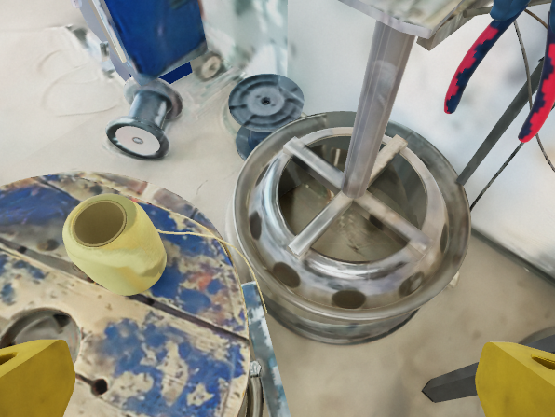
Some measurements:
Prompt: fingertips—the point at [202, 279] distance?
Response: around 35.9 centimeters

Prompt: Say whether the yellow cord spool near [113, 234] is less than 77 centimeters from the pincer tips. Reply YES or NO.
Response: YES

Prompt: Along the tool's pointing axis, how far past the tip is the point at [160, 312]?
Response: around 26.3 centimeters

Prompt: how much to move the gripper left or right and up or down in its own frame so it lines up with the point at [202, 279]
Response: 8.8 centimeters to the left, 18.7 centimeters down

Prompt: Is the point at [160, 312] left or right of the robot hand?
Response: left

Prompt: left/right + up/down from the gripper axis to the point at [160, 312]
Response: 12.8 centimeters to the left, 20.8 centimeters down

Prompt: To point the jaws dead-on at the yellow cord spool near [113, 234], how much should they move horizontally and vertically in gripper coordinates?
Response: 17.6 centimeters to the left, 13.0 centimeters down

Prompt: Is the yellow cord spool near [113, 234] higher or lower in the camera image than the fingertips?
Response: higher

